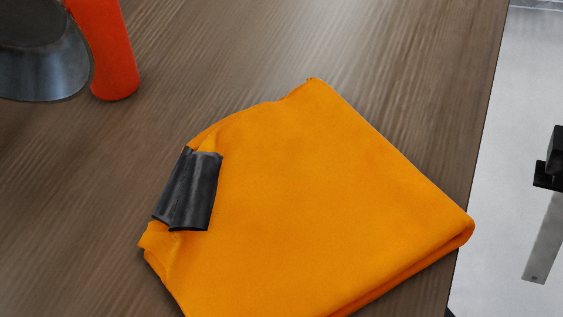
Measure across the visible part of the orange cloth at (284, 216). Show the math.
Physical span ≈ 14.7 cm
Edge pixels: (167, 288), (397, 149)
Span in the image = sqrt((397 - 167)^2 + (288 - 149)^2) = 269 px
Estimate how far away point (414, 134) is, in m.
0.410
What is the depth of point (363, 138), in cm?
38.3
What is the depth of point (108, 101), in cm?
45.1
